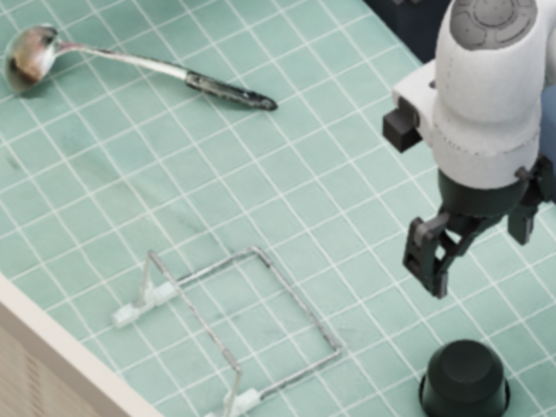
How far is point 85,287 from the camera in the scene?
3.58 meters

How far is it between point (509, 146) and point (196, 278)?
0.58 m

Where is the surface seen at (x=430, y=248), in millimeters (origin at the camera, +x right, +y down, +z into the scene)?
(126, 34, 3182)

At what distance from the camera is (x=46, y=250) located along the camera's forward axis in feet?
11.84

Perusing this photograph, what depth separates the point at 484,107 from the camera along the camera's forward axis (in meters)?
3.04

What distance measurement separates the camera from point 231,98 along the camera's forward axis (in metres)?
3.69

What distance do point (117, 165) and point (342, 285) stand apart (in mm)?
257

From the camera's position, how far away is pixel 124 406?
2.38m

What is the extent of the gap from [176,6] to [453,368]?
545mm

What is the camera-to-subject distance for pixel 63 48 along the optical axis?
12.088ft

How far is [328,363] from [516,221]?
327 mm

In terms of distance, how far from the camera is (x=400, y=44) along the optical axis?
147.64 inches

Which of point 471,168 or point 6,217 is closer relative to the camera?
point 471,168

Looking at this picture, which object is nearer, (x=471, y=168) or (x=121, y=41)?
(x=471, y=168)

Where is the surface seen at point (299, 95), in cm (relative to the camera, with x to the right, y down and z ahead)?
(2.1, -10.9, 371.4)

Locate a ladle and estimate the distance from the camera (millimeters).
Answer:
(36, 61), 3681 millimeters

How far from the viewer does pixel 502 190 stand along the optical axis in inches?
123.73

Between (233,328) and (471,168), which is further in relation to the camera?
(233,328)

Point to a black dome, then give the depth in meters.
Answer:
(457, 392), 3.439 meters
